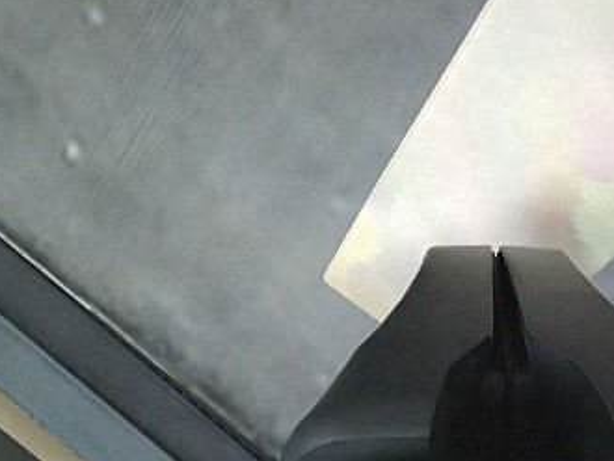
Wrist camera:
- end effector tip to the point at x=166, y=45 distance (centimeters): 37.1
- axial distance tip to the point at x=196, y=15 (centimeters): 31.7
- lateral correction for the point at x=196, y=15 (centimeters): left: 11.8
